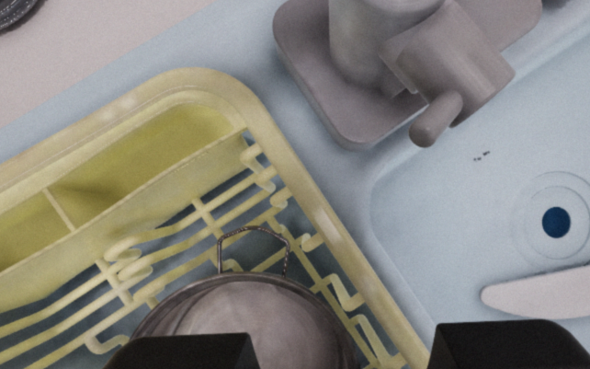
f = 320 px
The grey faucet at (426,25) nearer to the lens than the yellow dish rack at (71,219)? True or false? True
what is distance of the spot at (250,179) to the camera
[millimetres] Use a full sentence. From the viewpoint of this photo, the spot at (250,179) is 154 millimetres away.
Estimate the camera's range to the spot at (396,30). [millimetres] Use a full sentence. Looking through the camera, the spot at (396,30) is about 66 millimetres away.
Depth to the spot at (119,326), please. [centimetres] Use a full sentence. The camera sees the spot at (119,326) at a depth of 18 centimetres.
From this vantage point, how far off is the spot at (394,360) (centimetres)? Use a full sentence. Along the camera's viewing axis, the spot at (394,360) is 10 centimetres out.
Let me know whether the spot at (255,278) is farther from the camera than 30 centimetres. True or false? False
